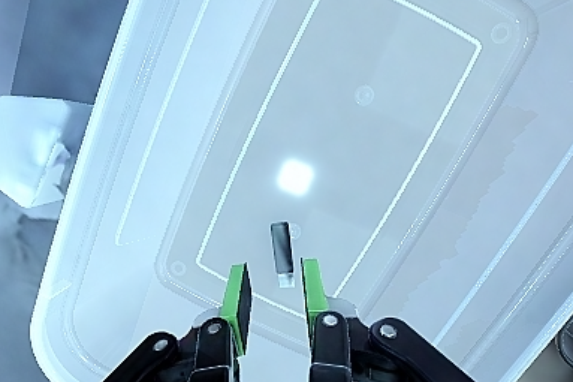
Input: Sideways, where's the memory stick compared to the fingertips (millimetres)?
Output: 6 right
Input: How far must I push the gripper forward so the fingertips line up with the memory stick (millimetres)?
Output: 68
